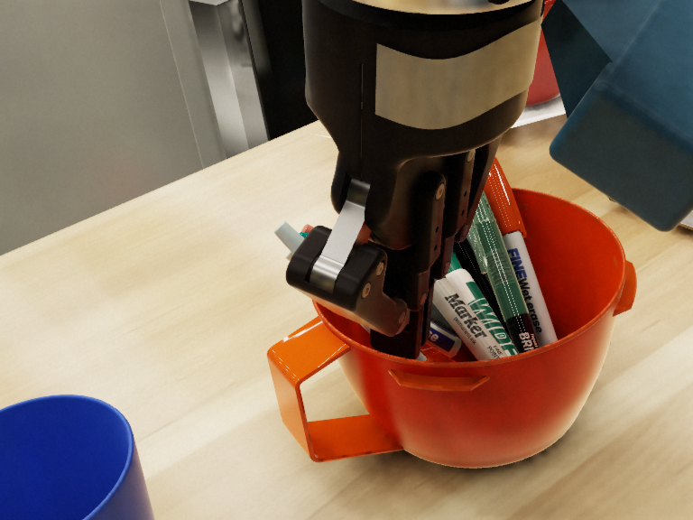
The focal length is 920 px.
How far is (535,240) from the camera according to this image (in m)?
0.456

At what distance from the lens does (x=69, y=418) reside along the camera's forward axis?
1.130ft

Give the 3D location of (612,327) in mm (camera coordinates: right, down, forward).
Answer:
(111, 28, 381)

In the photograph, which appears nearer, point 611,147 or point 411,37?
point 611,147

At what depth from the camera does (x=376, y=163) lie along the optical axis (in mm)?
290

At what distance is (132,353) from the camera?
519 millimetres

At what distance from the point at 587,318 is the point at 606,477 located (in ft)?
0.255

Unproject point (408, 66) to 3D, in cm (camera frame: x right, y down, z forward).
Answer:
(1.8, -5.5, 26.2)

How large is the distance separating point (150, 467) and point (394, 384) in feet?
0.472

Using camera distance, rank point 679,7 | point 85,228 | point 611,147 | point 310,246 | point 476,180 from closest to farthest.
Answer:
1. point 611,147
2. point 679,7
3. point 310,246
4. point 476,180
5. point 85,228

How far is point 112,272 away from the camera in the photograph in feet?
1.955

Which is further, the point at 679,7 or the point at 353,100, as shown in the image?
the point at 353,100

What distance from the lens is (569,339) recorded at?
1.155 ft

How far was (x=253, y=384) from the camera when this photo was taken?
1.578ft

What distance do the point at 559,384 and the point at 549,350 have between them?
0.077 feet

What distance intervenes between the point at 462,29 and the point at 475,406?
164 millimetres

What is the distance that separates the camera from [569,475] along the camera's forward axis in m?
0.399
